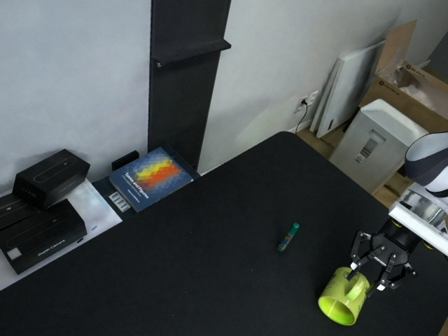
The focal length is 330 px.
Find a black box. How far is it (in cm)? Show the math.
Pixel: (38, 234)
Opposite edges: (31, 216), (53, 253)
Apparent span = √((53 − 31)² + (253 − 216)²) = 43 px
Real span ≈ 12.2 cm
Distance from the camera = focal length × real span / apparent span = 330 × 12.2 / 43 = 93.6 cm
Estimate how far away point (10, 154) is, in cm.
96.5
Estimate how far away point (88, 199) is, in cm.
106.5
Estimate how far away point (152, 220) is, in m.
0.831
